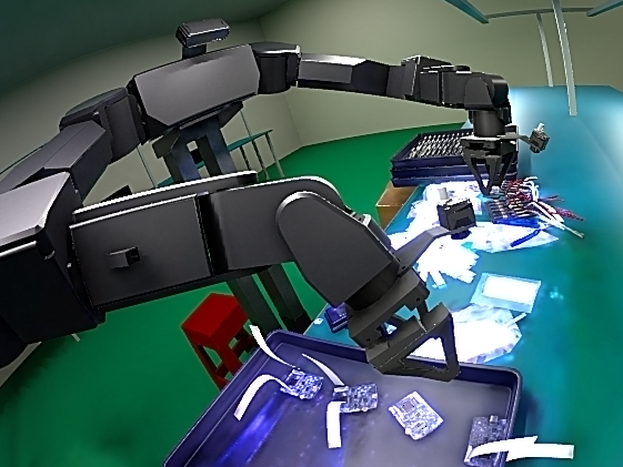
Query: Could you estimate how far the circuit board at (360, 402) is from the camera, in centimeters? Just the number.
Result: 34.9
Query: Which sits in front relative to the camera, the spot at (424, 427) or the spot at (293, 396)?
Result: spot at (424, 427)
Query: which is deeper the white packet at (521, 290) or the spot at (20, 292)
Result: white packet at (521, 290)
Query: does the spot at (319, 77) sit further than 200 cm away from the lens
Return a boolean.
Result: False
